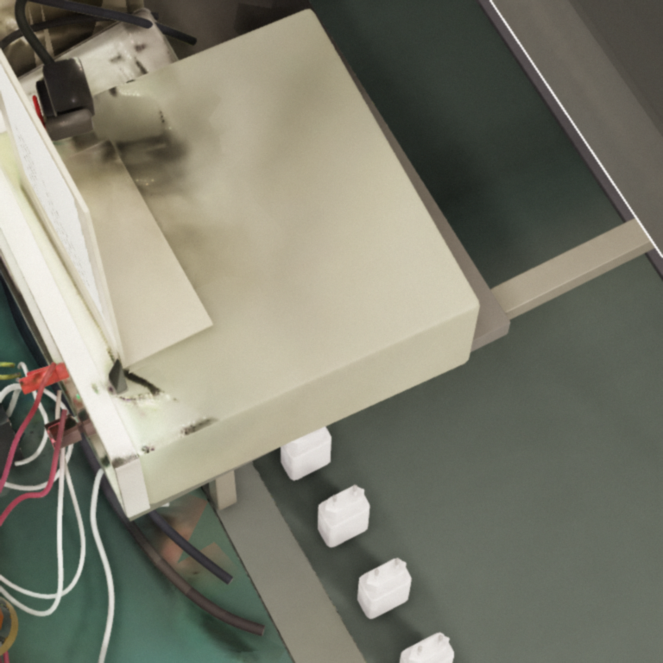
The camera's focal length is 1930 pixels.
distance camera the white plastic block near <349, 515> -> 1.59 m
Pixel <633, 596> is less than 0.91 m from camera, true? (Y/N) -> N
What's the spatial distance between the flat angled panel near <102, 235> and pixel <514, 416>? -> 0.42 m
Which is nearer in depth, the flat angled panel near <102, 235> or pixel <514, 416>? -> The flat angled panel near <102, 235>
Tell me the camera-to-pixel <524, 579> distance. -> 1.62 m
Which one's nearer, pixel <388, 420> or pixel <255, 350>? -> Pixel <255, 350>
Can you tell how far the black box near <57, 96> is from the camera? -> 1.45 m
